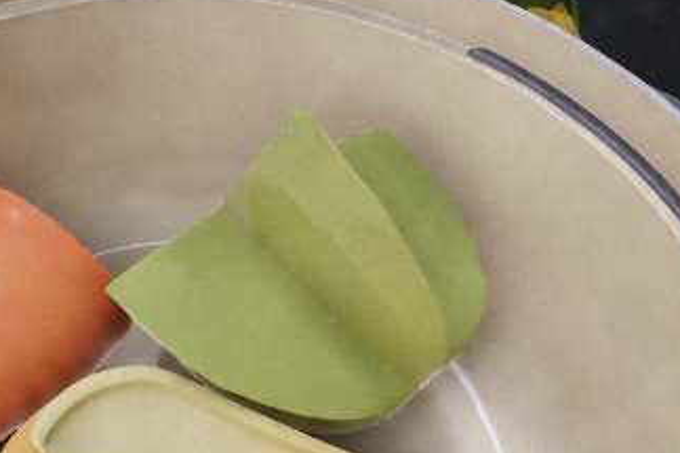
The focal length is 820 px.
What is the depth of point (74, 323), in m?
0.102
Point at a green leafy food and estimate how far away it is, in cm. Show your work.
Position in the image: (300, 258)
Edge pixels: (231, 193), (414, 394)
Apparent size = √((414 − 231)² + (394 − 193)²) = 272 px
Physical size ≈ 3.5 cm
Distance = focal length × physical size / apparent size = 820 × 3.5 / 272 = 10.6 cm
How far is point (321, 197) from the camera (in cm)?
10.1
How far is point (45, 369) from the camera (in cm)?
10.1
